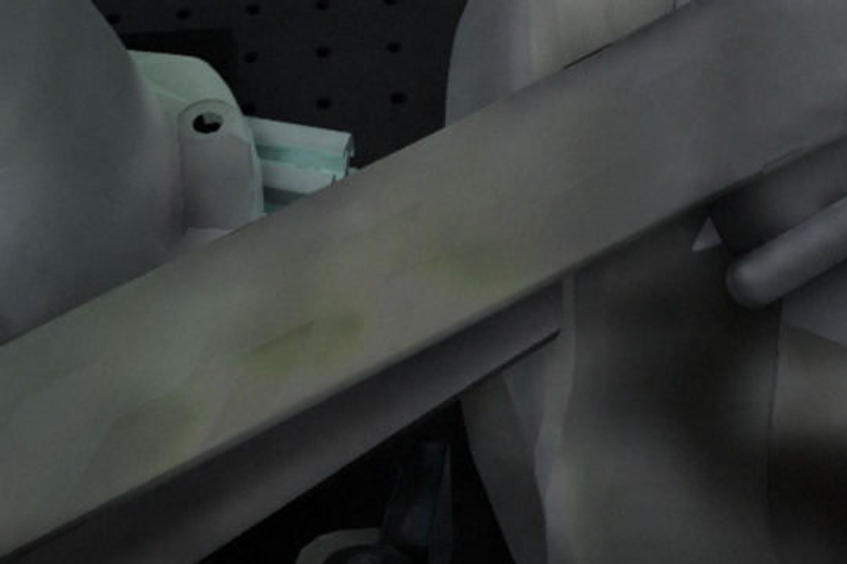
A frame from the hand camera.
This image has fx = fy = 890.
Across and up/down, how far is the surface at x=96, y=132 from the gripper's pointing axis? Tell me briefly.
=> It's 12.3 cm left and 5.8 cm up.
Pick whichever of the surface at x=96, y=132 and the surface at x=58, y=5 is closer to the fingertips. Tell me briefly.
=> closer: the surface at x=96, y=132
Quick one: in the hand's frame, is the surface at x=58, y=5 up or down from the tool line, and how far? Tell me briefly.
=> It's 8.5 cm up.
